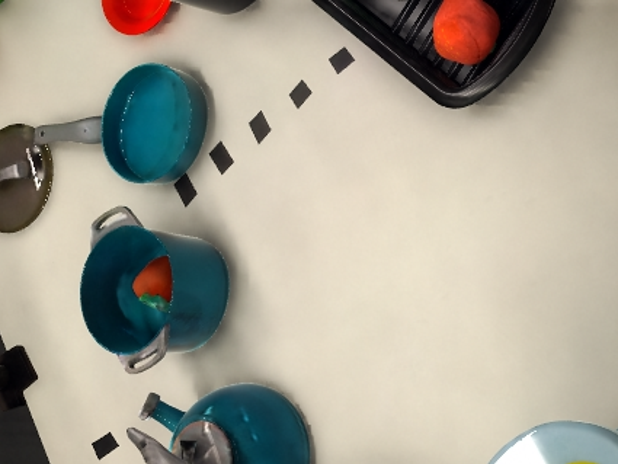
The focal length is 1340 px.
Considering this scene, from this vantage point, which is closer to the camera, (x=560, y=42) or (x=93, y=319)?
(x=560, y=42)

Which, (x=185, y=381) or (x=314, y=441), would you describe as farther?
(x=185, y=381)

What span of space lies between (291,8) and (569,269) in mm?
360

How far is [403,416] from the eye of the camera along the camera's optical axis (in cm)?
109.7

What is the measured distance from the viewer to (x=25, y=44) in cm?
139.9

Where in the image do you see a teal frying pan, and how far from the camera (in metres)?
(135, 122), 1.295 metres

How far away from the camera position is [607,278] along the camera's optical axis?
100.8 cm

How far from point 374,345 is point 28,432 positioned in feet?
2.576

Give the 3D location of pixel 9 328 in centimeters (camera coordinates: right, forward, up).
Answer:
(-30.7, 137.3, -9.8)

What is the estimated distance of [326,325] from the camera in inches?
45.23

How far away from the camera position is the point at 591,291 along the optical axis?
1.014 metres

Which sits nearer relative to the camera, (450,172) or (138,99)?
(450,172)

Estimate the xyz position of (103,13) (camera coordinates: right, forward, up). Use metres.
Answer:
(-0.204, 1.337, 0.218)

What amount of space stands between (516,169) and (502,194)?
0.023 meters

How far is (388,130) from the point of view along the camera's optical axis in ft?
3.710

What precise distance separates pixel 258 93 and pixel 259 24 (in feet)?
0.212

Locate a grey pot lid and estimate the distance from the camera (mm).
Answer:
(3, 163), 1384 mm

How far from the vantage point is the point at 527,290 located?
41.11 inches

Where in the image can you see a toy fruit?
[470, 19]

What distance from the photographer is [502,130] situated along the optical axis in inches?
42.11

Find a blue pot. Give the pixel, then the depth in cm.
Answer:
(112, 258), 122.7 cm

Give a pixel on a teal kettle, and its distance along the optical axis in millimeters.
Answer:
[271,419], 1130 millimeters
